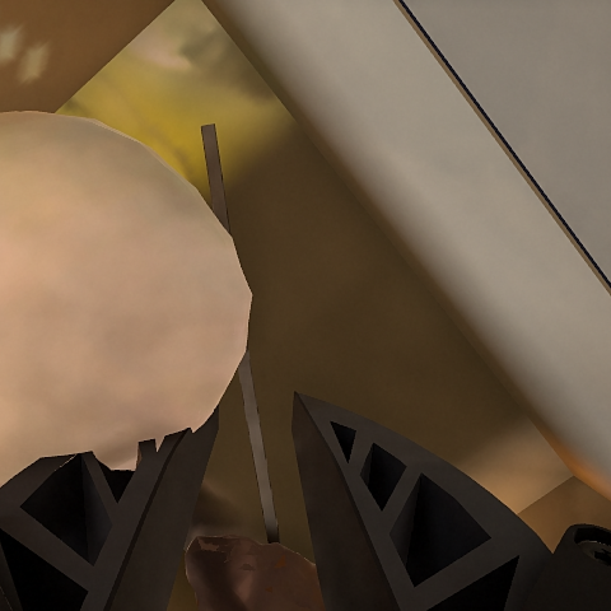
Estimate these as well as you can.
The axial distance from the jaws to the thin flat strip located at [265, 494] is 0.9 cm.
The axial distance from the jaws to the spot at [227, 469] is 1.1 cm.
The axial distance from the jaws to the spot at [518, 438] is 1.3 cm.
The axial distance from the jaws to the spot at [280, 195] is 2.3 cm.
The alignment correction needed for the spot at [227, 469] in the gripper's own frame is 0.7 cm left and 1.9 cm down.
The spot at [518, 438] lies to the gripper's right.
